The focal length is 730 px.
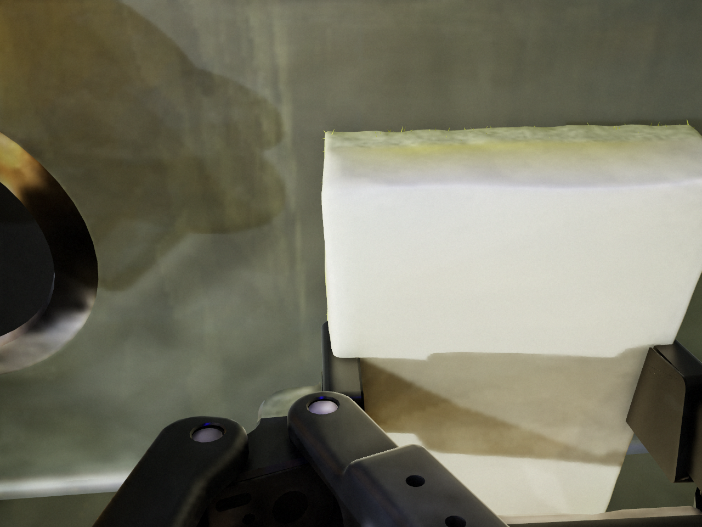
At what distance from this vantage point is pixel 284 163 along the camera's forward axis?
0.621 ft

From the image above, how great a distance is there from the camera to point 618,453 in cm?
16.5

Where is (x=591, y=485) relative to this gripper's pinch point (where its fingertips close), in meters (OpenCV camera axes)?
(0.028, 0.034, 0.004)

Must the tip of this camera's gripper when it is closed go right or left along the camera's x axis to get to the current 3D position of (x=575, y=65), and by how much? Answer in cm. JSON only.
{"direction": "right", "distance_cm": 2.4}

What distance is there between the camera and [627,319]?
13.8cm

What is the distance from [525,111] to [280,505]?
0.116m

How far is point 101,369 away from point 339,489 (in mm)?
156

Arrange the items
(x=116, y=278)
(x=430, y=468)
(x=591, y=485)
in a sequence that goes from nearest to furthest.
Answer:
1. (x=430, y=468)
2. (x=591, y=485)
3. (x=116, y=278)

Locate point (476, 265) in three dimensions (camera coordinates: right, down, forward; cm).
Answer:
(2.2, 0.0, 12.8)

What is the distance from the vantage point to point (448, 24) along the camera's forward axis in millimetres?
168

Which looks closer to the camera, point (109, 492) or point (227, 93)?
point (227, 93)

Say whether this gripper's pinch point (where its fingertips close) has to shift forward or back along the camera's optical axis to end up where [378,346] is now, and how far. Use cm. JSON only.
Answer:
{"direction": "back", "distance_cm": 3.1}

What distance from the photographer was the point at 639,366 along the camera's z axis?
147mm

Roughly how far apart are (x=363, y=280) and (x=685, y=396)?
0.061m

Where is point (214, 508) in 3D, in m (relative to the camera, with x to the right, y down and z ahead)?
(-0.021, 0.037, 0.109)

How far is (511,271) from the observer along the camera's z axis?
0.425 feet

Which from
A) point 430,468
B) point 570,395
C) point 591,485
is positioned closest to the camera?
point 430,468

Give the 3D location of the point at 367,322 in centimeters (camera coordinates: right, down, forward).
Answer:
(0.3, 1.1, 13.5)

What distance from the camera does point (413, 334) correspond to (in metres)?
0.139

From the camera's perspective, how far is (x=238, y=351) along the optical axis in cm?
23.3

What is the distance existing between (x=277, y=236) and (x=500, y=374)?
0.268 feet

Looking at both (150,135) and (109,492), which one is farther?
(109,492)

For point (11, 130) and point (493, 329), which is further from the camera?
point (11, 130)

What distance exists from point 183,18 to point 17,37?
38mm

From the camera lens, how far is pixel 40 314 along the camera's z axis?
219mm

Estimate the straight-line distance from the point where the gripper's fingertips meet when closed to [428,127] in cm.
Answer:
5.6

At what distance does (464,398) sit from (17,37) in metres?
0.128
